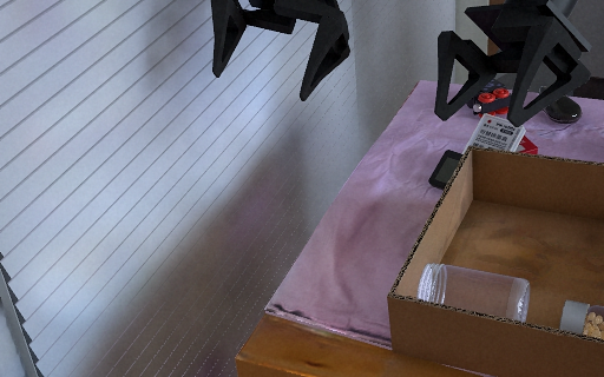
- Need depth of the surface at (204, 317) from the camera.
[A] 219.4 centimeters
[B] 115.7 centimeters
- [B]
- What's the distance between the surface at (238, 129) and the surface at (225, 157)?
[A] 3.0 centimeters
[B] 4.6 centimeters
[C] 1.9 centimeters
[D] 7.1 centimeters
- [B]
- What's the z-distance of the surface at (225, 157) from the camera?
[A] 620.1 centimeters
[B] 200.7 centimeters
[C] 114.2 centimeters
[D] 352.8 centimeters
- [C]
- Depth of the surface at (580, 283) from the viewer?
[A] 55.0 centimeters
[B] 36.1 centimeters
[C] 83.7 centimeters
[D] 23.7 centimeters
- [C]
